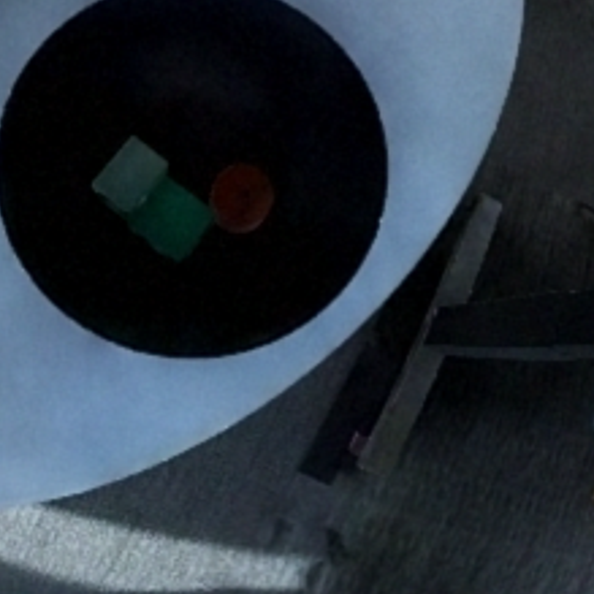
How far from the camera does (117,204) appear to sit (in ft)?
0.751

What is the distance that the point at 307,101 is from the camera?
0.262m

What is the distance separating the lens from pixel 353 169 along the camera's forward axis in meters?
0.252

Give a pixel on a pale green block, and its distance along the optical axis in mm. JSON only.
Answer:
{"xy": [142, 161], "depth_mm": 231}

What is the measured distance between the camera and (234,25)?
242mm

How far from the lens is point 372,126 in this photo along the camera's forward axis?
232mm

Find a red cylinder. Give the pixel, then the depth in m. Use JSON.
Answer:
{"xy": [250, 202], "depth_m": 0.250}

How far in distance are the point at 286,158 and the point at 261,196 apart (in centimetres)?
4.0

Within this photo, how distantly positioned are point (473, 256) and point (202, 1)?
2.864 ft

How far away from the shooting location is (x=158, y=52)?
250mm

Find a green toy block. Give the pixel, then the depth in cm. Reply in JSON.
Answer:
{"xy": [174, 221], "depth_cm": 24.5}

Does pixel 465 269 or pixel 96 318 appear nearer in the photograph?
pixel 96 318

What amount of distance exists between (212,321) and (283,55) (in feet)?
0.448

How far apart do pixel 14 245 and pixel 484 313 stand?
73.2cm

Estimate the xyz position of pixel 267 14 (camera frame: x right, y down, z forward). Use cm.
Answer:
(-1.4, -13.4, 23.1)

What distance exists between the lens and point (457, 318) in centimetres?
88.6

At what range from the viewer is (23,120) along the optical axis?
0.210 m

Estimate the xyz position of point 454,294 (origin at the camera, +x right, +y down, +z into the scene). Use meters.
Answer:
(0.296, 0.002, 0.993)

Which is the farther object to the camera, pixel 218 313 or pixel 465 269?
pixel 465 269

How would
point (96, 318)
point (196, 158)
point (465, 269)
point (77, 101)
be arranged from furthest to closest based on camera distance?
1. point (465, 269)
2. point (196, 158)
3. point (77, 101)
4. point (96, 318)
